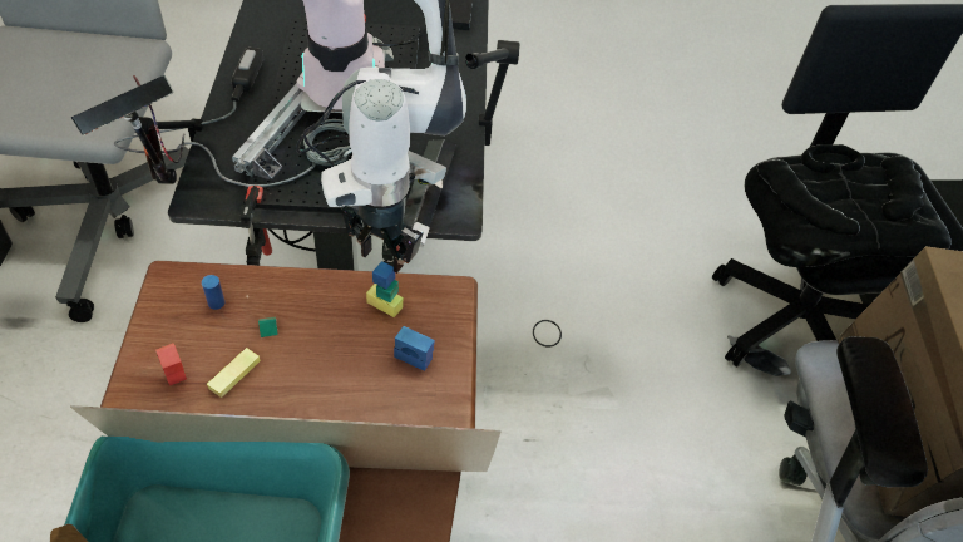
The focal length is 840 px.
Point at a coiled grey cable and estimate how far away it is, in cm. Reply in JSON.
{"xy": [317, 159], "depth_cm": 167.0}
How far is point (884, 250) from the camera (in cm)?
200.4
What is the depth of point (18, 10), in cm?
233.7
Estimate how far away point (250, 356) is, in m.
1.404
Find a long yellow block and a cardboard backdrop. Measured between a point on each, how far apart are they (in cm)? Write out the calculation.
Long yellow block: pixel (233, 369), depth ≈ 138.6 cm
Cardboard backdrop: pixel (443, 452), depth ≈ 131.7 cm
Gap across the image ≈ 36.9 cm
Depth gap = 138.6 - 131.7 = 6.9 cm
Straight-line distance = sqrt(gap across the image^2 + depth gap^2) = sqrt(36.9^2 + 6.9^2) = 37.5 cm
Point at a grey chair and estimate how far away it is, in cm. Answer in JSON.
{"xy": [849, 457], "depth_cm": 141.8}
